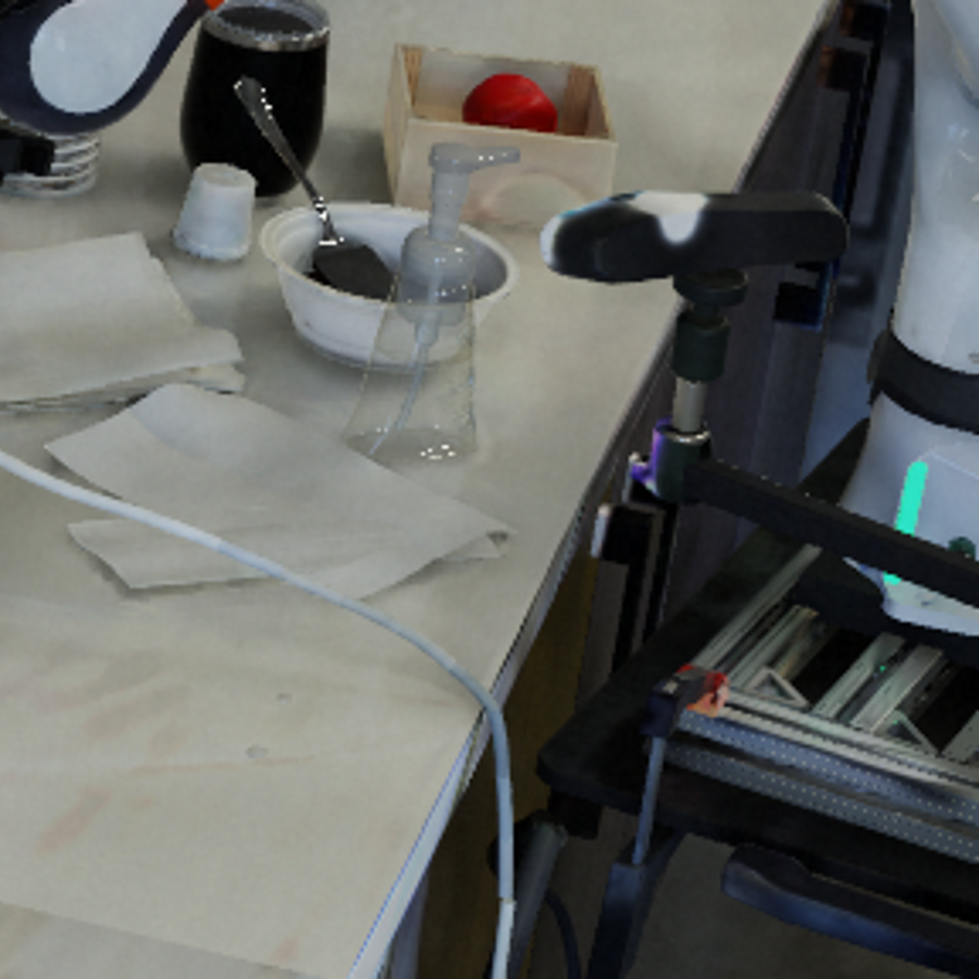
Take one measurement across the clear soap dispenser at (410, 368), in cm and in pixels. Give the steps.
Actual span ≈ 6.3 cm
Endpoints: (367, 360), (475, 381)
Span in pixels = √((475 - 367)² + (381 - 360)²) = 110 px
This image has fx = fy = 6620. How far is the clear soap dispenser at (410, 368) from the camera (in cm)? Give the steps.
Distance from the camera = focal length · actual span / span in pixels = 6620 · 6.3 / 110 = 379.1 cm
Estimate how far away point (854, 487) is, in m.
3.84
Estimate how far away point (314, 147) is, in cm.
410.1
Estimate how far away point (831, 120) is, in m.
5.00
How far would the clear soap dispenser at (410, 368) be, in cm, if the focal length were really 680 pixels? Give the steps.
Distance from the camera = focal length · actual span / span in pixels = 680 · 6.3 / 110 = 38.9 cm
